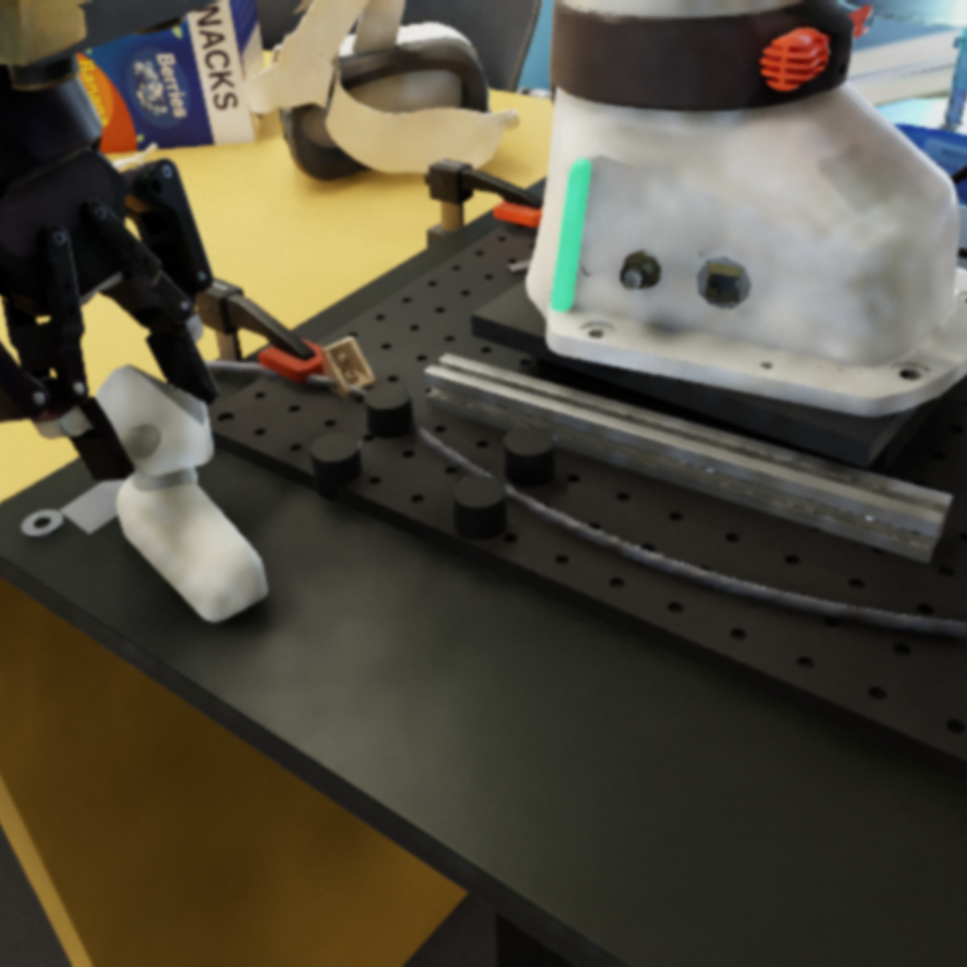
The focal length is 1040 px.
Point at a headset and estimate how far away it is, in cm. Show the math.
Location: (428, 119)
Opposite edges: (246, 96), (485, 76)
Size in pixels = sqrt((485 - 246)**2 + (96 - 76)**2) = 240 px
Physical size ~ 20.4 cm
Depth = focal length * physical size / size in pixels = 1040 * 20.4 / 240 = 88.4 cm
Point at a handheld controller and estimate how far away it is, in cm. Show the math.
Location: (158, 440)
Opposite edges: (127, 365), (218, 620)
Size in pixels = sqrt((218 - 127)**2 + (620 - 365)**2) = 271 px
Physical size ~ 11.9 cm
Depth = focal length * physical size / size in pixels = 1040 * 11.9 / 271 = 45.7 cm
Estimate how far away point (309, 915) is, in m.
1.13
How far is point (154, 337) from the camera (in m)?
0.47
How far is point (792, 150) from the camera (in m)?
0.42
